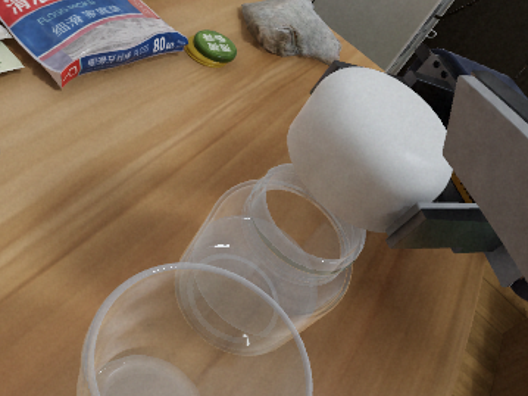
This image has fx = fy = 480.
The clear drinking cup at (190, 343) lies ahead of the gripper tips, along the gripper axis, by 5.3 centimetres.
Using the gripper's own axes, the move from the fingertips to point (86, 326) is 6.9 centimetres left, 14.2 centimetres down and 6.7 centimetres forward.
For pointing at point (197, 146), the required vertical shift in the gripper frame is down.
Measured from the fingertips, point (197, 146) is 24.5 centimetres away.
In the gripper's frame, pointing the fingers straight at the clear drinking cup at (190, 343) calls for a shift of 1.6 centimetres left and 13.5 centimetres down.
